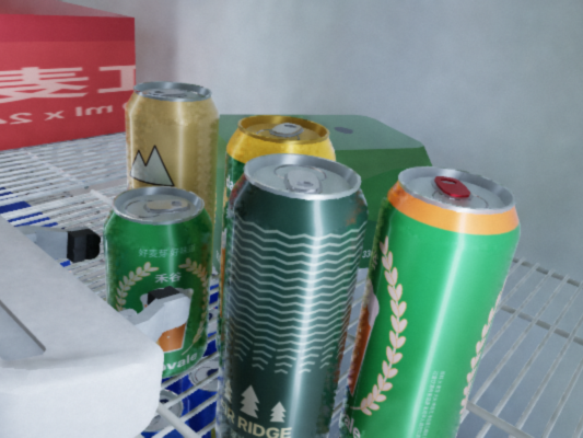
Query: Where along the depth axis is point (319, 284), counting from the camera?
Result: 22.8cm
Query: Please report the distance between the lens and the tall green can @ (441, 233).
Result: 22.1cm
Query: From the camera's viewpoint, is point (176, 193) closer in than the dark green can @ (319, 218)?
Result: No
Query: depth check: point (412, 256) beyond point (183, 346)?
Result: No
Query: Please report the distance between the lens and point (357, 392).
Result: 27.8cm
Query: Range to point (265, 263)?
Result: 22.5cm
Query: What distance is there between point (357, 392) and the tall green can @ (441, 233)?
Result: 10.7cm
